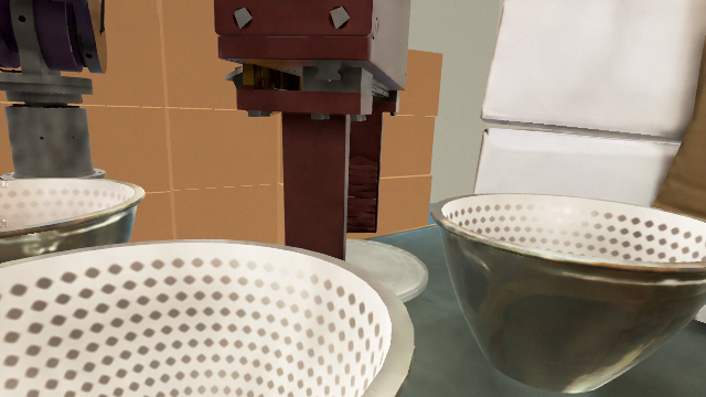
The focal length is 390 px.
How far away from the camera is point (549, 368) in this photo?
3.93 inches

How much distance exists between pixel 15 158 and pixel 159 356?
0.679m

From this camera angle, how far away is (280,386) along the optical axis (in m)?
0.086

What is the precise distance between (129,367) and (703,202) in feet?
0.634

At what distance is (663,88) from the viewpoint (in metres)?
0.164

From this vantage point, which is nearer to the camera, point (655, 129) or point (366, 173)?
point (655, 129)

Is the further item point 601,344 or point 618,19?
point 618,19

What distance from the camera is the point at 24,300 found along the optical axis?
0.073 metres

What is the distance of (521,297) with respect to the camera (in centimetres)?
9.0

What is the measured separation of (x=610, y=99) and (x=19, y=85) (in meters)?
0.692

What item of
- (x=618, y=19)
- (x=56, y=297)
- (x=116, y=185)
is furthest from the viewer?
(x=618, y=19)

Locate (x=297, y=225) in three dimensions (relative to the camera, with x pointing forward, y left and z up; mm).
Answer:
(144, 20, -10)

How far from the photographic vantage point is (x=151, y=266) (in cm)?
8.7

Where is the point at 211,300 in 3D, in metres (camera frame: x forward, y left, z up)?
(0.091, 0.033, -0.023)

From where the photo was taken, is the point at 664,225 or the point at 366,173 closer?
the point at 664,225

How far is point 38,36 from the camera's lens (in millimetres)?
544

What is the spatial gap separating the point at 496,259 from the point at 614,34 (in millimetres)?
147

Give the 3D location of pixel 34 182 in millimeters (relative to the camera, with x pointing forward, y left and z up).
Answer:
(152, 123, 6)

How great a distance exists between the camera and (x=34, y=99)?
566 millimetres

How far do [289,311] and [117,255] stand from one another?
0.126 feet

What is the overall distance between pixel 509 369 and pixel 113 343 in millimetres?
100

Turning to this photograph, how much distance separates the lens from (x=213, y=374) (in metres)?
0.090

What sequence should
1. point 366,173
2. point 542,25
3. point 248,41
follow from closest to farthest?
point 248,41 → point 542,25 → point 366,173
